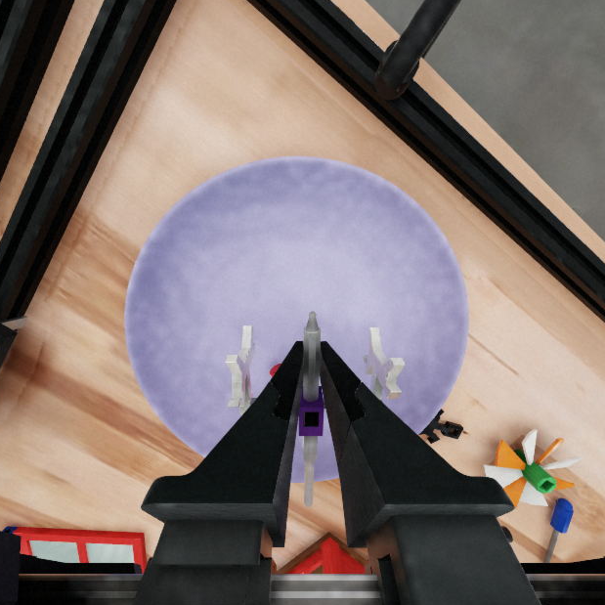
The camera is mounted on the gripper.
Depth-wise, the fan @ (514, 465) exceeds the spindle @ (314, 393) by 10 centimetres.
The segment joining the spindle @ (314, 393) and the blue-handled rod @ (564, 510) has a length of 35 centimetres.
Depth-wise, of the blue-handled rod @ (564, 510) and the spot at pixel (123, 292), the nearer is the spot at pixel (123, 292).
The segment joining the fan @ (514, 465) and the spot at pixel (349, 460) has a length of 26 centimetres.
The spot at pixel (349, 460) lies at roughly 7 centimetres from the camera.
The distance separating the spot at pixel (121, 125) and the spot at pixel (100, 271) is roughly 11 centimetres.
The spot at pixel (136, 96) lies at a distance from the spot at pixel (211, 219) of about 10 centimetres.
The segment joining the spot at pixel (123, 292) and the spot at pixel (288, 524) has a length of 30 centimetres.
